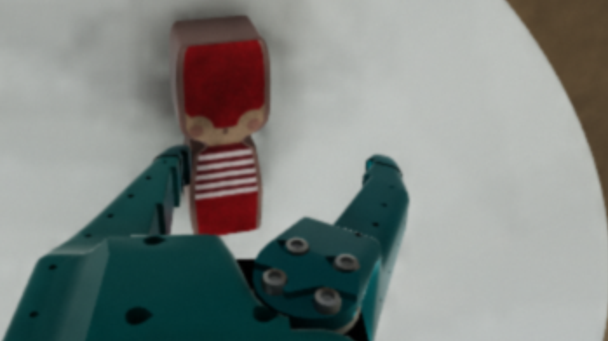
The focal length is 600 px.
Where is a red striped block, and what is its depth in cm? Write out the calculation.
Location: (225, 199)
Opposite edges: (179, 126), (264, 126)
Size in pixels = 264 - 179 = 85 px
Physical size: about 2.7 cm
Distance = focal length * physical size / size in pixels = 600 * 2.7 / 85 = 19.1 cm
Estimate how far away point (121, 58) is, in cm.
18.9
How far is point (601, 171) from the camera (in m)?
1.344
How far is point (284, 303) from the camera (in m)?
0.103
